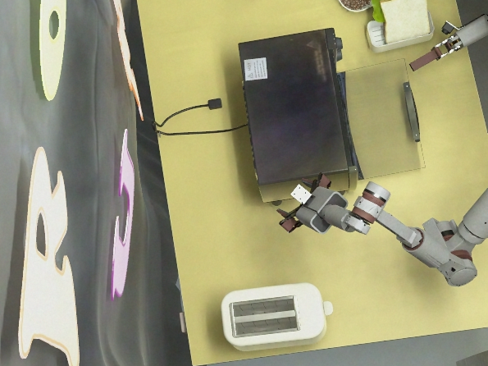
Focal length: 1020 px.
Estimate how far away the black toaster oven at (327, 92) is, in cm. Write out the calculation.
Actual span ≈ 39.3 cm
Edges: (317, 29), (344, 192)
Apparent span = √((344 - 317)² + (192 - 29)²) = 165 px
Distance = focal length × actual span / apparent span = 1020 × 39.3 / 165 = 242.9 cm
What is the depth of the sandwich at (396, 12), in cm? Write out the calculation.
Actual span ≈ 13.0 cm
Edges: (374, 18), (427, 6)
Apparent span = √((427 - 374)² + (18 - 6)²) = 54 px
Distance = focal length × actual span / apparent span = 1020 × 13.0 / 54 = 245.6 cm
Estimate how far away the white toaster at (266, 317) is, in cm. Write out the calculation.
Actual span ≈ 25.4 cm
Edges: (222, 322), (332, 310)
Apparent span = √((332 - 222)² + (322 - 310)²) = 111 px
Distance = focal length × actual span / apparent span = 1020 × 25.4 / 111 = 233.4 cm
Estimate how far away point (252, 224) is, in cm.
253.0
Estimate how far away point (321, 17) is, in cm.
263.0
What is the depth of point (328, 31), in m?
2.403
